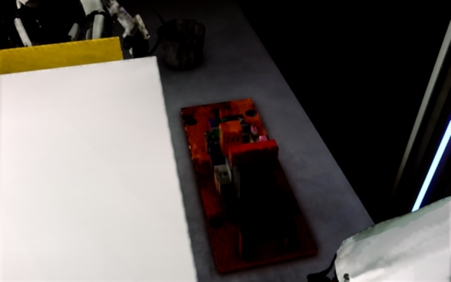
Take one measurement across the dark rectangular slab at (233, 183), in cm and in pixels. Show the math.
Physical span ~ 12.3 cm
Edges: (199, 192), (283, 172)
Span in the image = sqrt((283 - 199)**2 + (192 - 172)**2) = 86 px
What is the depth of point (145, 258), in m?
0.23
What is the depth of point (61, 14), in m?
0.58
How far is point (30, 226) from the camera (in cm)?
24.3
